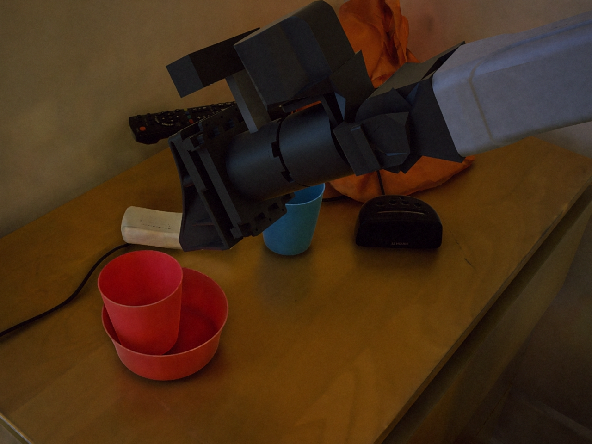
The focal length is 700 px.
Tell me which of the surface at (57, 186) and the pink cup at (147, 284) is more distant from the lens. the surface at (57, 186)
Tell me which of the black power cord at (17, 326) and the surface at (418, 213) is more distant from the lens. the surface at (418, 213)
Tell me which of the surface at (393, 47) and the white remote at (155, 237) is more distant from the lens. the surface at (393, 47)
Tell me which of the surface at (459, 14) and the surface at (31, 79) is more distant from the lens. the surface at (459, 14)
Estimate how far from the lens the surface at (463, 48) is. about 438 millimeters
Can you tell how far the surface at (392, 84) is from the camera? about 446 millimeters
